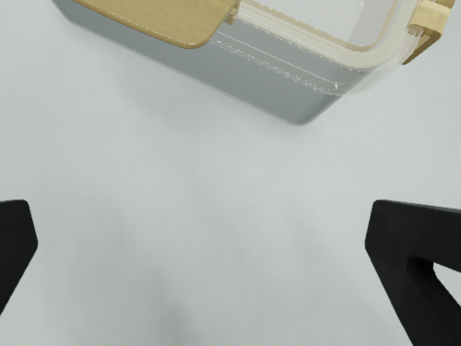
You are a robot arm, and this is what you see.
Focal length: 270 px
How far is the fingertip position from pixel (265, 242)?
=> 86 millimetres.
